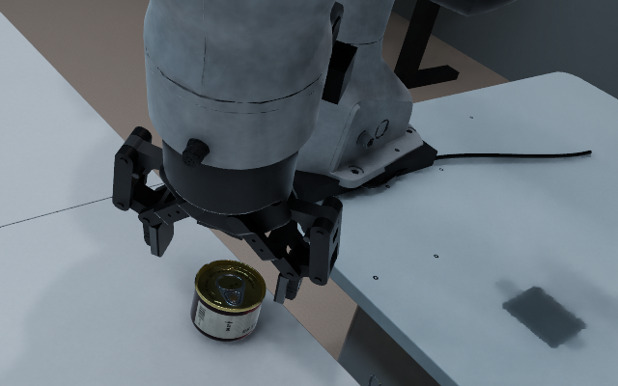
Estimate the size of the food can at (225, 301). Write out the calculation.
Actual span ≈ 6.2 cm
Endpoints: (216, 340), (236, 261)
Apparent span = √((236 - 216)² + (340 - 261)²) = 81 px
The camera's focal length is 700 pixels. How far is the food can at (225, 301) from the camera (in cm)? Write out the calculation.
Depth = focal length × actual span / apparent span = 700 × 6.2 / 81 = 53.6 cm
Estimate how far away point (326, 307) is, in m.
1.690
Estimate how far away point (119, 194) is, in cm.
44.5
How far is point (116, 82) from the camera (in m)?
2.330
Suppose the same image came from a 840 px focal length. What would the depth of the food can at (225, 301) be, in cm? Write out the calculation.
Depth = focal length × actual span / apparent span = 840 × 6.2 / 81 = 64.3 cm
